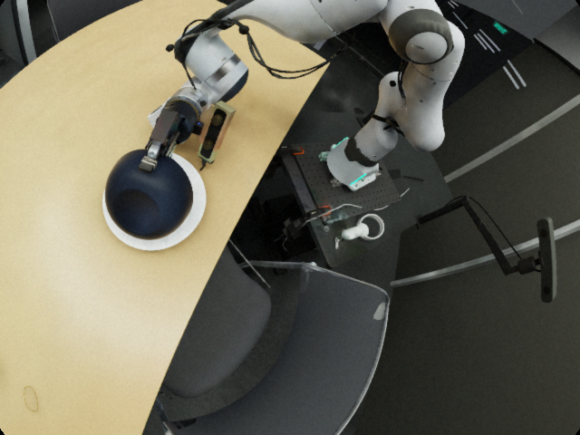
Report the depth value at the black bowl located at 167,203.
Roughly 13.9 in.

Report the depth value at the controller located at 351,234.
Roughly 30.6 in.

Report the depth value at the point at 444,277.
Roughly 63.5 in.

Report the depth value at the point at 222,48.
Roughly 15.9 in.

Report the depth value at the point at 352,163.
Roughly 29.7 in.

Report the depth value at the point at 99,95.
Roughly 18.4 in.

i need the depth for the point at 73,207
Roughly 14.8 in.

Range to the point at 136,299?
Roughly 15.3 in.

